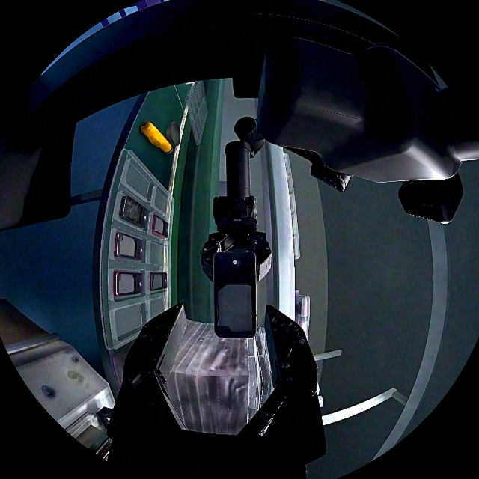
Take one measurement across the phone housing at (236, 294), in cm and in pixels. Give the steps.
Real size ~ 5.3 cm
Opposite edges: (213, 295), (257, 294)
Apparent size = sqrt((257 - 213)**2 + (295 - 294)**2) = 44 px
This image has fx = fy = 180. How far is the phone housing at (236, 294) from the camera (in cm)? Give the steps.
Distance from the camera = focal length * real size / apparent size = 180 * 5.3 / 44 = 21.7 cm
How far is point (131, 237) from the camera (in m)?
0.361
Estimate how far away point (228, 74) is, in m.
0.232
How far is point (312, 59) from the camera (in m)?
0.109
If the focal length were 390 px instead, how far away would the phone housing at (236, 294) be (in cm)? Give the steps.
Distance from the camera = focal length * real size / apparent size = 390 * 5.3 / 44 = 47.0 cm
